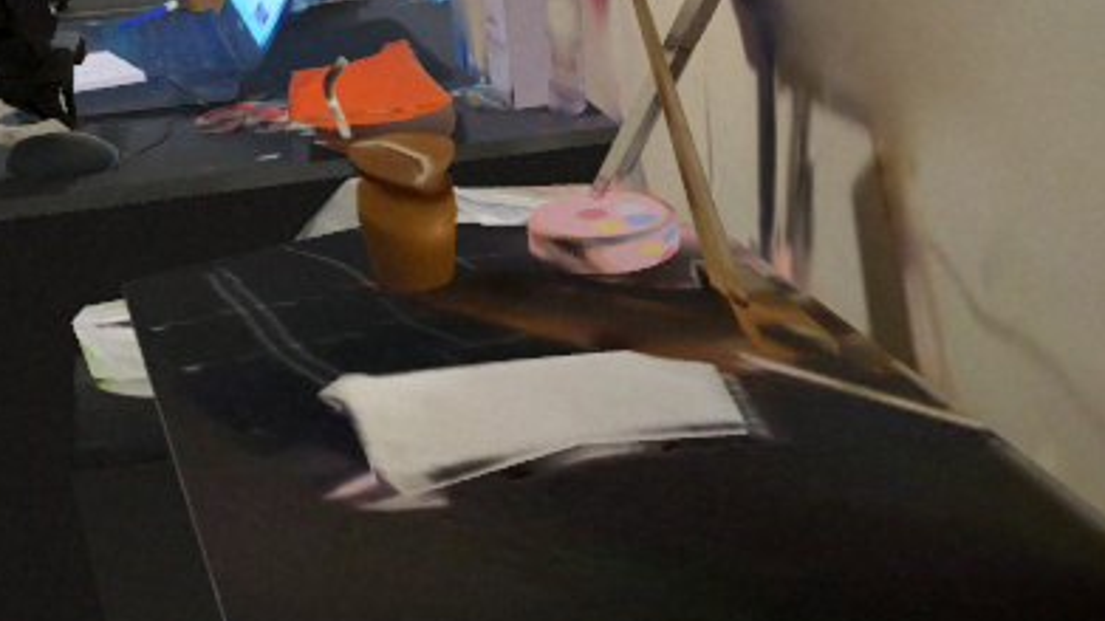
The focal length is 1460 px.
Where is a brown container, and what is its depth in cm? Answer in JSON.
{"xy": [399, 201], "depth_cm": 108.2}
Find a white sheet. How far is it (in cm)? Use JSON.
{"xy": [411, 413], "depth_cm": 92.0}
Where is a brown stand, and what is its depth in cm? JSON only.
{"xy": [798, 334], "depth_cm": 100.1}
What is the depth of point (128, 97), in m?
1.59
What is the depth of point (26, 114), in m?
1.53
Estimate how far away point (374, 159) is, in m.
1.07
